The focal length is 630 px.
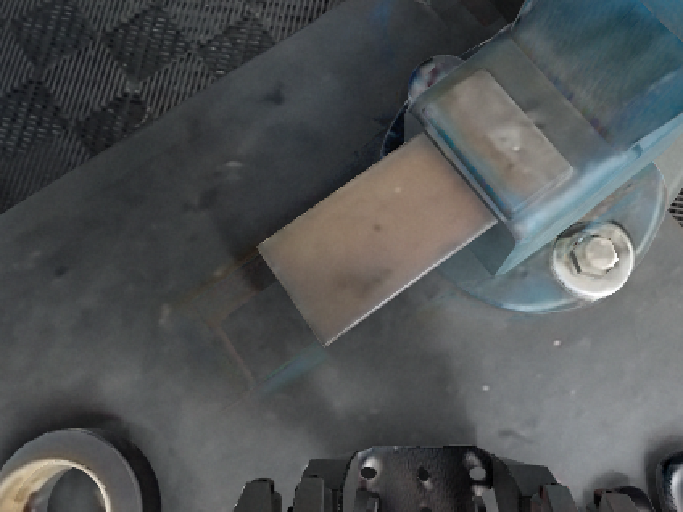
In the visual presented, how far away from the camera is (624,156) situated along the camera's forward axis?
0.621ft

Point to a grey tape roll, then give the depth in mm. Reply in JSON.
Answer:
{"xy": [132, 495], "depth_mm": 228}

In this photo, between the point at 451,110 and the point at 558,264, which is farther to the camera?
the point at 558,264

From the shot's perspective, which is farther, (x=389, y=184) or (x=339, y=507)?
(x=389, y=184)

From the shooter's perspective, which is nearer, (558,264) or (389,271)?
(389,271)

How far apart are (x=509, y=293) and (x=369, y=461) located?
82 mm

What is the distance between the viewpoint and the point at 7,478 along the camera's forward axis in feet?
0.768

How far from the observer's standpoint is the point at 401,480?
219mm

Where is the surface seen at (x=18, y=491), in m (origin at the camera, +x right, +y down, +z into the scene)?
(-0.116, 0.085, 0.232)

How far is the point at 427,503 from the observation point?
0.709 feet

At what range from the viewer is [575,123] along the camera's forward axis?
0.193 meters

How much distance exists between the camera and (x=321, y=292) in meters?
0.196

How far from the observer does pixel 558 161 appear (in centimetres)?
19.1

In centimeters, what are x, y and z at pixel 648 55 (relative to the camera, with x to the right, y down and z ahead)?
(8.4, -5.5, 17.1)

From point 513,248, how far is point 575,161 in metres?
0.033

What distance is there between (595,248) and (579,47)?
0.265 feet

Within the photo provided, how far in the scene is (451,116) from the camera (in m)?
0.198

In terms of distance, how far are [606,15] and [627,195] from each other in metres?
0.091
